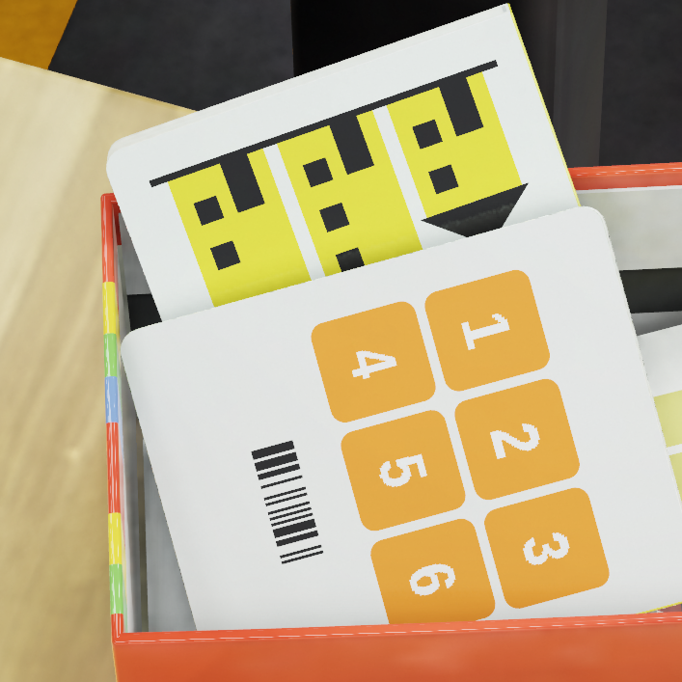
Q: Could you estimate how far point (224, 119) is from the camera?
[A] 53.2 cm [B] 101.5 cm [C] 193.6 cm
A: B
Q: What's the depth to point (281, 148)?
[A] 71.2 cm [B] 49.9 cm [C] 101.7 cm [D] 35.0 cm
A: C
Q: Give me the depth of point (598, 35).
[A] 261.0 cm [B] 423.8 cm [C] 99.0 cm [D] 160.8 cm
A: D
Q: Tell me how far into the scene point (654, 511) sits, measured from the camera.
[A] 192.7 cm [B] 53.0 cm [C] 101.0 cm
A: C
